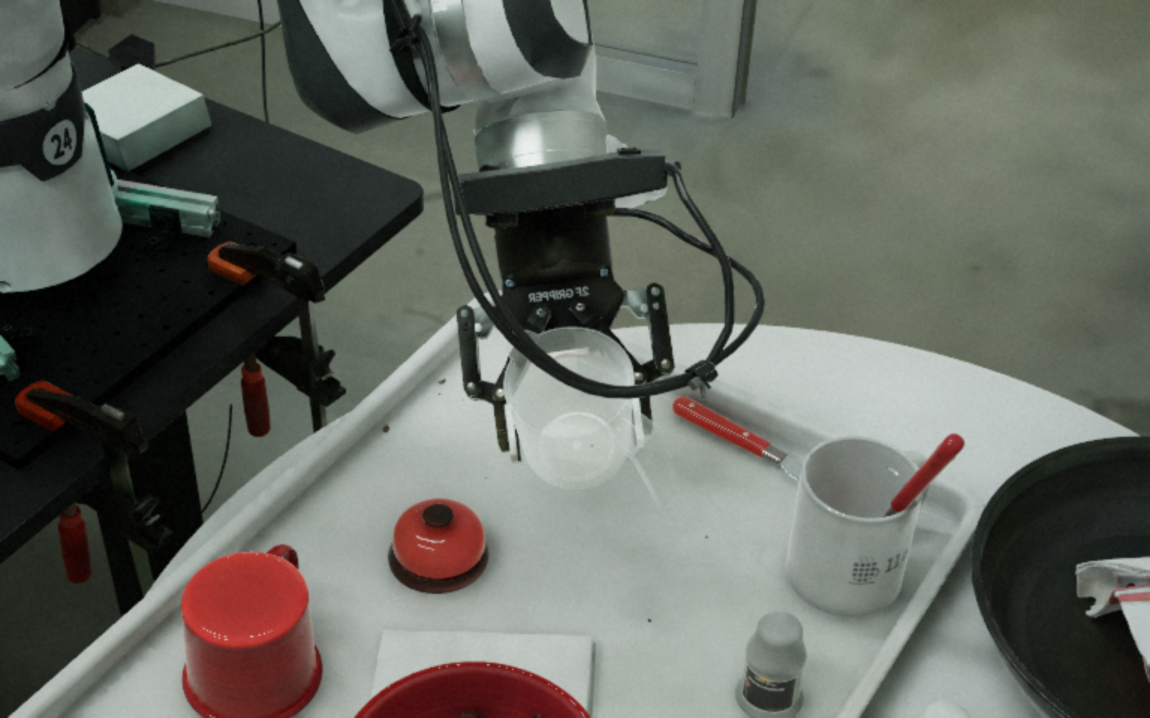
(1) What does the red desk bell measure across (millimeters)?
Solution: 68
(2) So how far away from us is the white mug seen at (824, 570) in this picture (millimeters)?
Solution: 1184
